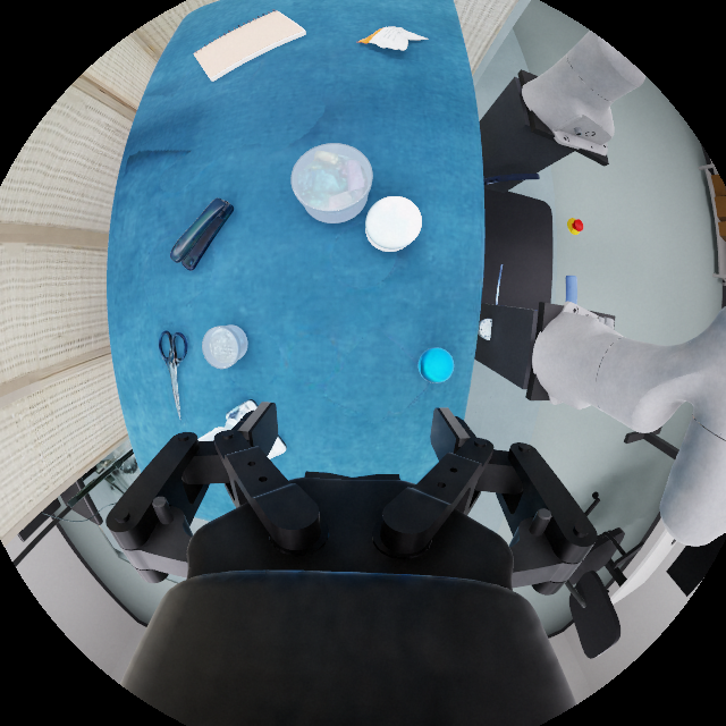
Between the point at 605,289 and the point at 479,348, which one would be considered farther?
the point at 605,289

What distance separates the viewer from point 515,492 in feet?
0.309

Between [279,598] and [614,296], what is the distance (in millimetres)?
1867

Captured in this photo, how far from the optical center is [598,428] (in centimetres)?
131.3

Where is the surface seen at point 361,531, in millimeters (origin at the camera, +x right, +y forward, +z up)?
(0, 61, -42)

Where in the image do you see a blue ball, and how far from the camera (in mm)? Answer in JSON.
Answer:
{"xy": [432, 362], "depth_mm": 368}

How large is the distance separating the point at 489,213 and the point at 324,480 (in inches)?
44.76

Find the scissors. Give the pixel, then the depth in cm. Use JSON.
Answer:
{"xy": [176, 396], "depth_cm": 42.1}

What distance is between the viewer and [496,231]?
913 mm

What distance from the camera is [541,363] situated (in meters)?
0.389

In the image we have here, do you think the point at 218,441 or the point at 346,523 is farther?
the point at 218,441

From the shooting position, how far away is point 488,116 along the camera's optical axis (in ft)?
1.413

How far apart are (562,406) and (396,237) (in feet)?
4.835

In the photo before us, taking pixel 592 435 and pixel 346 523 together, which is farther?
pixel 592 435

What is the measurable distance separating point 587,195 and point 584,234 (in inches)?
9.74

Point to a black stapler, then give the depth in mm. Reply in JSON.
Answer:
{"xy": [208, 225], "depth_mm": 328}

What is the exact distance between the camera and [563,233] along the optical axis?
3.396ft

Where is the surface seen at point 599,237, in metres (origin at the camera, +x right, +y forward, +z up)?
(1.307, 1.029, 0.693)

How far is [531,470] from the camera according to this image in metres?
0.081

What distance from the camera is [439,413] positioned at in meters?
0.135
